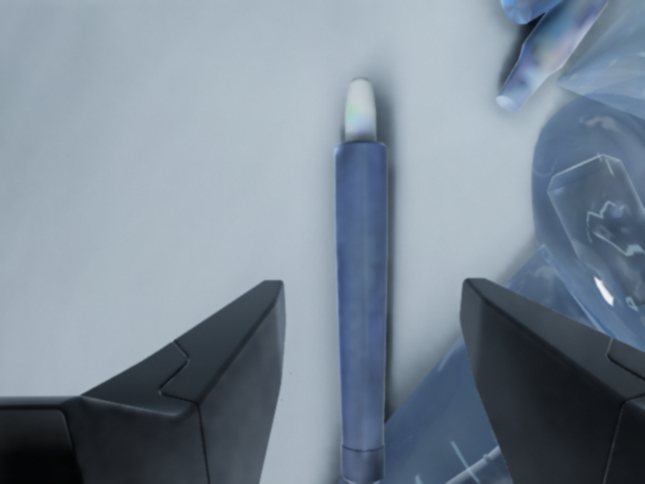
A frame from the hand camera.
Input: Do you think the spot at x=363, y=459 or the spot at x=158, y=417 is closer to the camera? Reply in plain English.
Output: Pretty sure it's the spot at x=158, y=417.
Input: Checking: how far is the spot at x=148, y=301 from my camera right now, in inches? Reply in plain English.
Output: Depth: 6.6 inches.
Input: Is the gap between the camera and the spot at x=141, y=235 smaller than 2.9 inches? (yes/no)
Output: No
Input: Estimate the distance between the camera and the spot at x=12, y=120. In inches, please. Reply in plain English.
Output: Maybe 6.6 inches.
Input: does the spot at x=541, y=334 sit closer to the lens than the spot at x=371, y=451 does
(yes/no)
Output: Yes
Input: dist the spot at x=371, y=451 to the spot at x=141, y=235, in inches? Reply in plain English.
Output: 3.9 inches or so.
